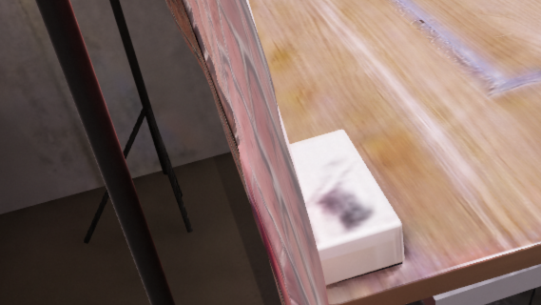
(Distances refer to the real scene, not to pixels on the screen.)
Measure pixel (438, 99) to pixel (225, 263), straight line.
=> Approximately 1.17 m
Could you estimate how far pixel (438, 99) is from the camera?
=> Approximately 0.72 m
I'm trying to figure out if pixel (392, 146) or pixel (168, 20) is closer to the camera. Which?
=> Pixel (392, 146)
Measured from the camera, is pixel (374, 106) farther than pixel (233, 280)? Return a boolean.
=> False
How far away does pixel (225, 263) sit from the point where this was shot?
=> Approximately 1.80 m
